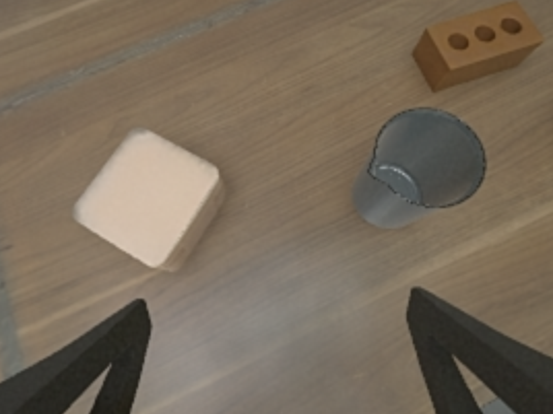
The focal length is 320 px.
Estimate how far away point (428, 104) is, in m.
0.344
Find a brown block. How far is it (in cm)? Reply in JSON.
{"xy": [459, 52], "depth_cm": 31.6}
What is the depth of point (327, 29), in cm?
37.5
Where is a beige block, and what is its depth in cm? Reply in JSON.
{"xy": [147, 194], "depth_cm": 26.9}
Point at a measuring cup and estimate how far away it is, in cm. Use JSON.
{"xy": [409, 163], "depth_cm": 30.7}
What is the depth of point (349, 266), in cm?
30.0
